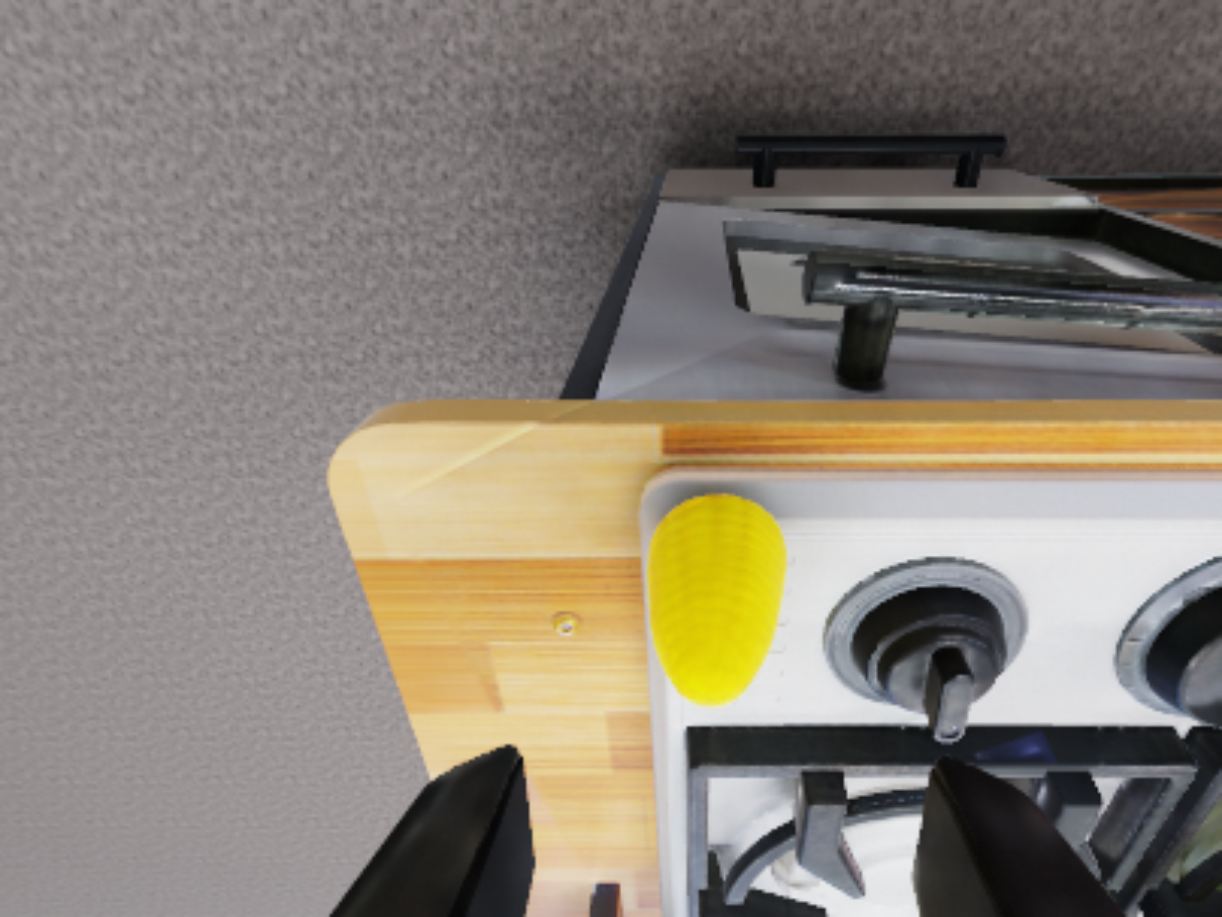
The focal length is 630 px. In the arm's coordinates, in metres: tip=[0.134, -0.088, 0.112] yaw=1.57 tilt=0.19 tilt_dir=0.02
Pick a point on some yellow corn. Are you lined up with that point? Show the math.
Yellow corn: pixel (706, 658)
Where the gripper would land: (716, 688)
Gap right in the picture ~ -0.002 m
Gap up in the picture ~ 0.005 m
Picture right, in the arm's axes = (cos(yaw), sin(yaw)) = (cos(1.57), sin(1.57)) = (0.001, 1.000)
Picture up, in the arm's axes = (-sin(yaw), cos(yaw)) = (-1.000, 0.001)
Move = gap right * picture right + gap up * picture up = -0.002 * (0.001, 1.000) + 0.005 * (-1.000, 0.001) = (-0.005, -0.002) m
New position = tip + move = (0.134, -0.088) + (-0.005, -0.002) = (0.129, -0.090) m
Distance to move = sqrt((-0.005)**2 + (-0.002)**2) = 0.005 m
Lined up (within 0.02 m)? 0.005 < 0.02, so yes
